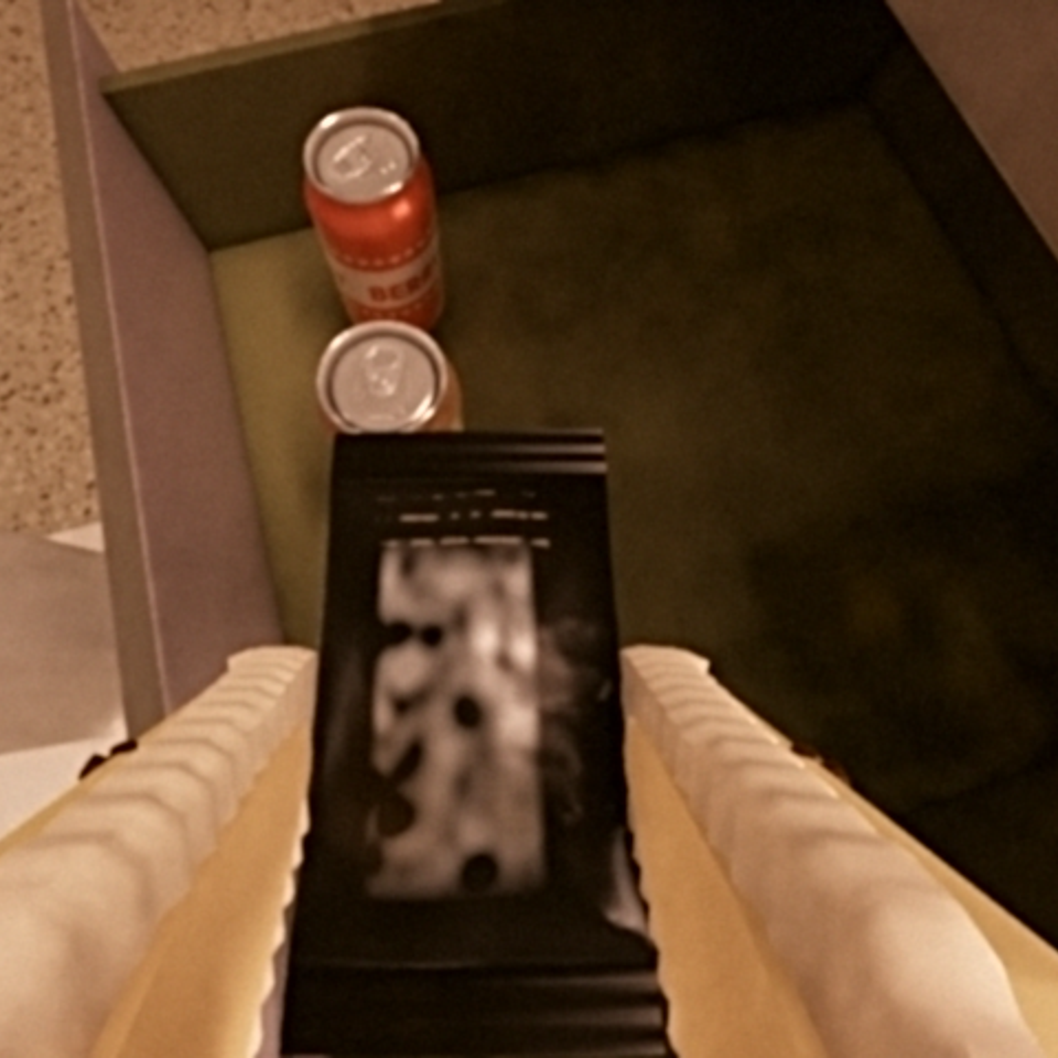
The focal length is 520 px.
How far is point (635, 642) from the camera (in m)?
0.306
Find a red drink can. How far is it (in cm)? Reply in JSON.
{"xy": [355, 190], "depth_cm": 24.7}
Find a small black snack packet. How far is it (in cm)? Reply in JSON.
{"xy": [400, 882], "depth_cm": 9.1}
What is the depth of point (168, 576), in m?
0.205
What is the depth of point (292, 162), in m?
0.330
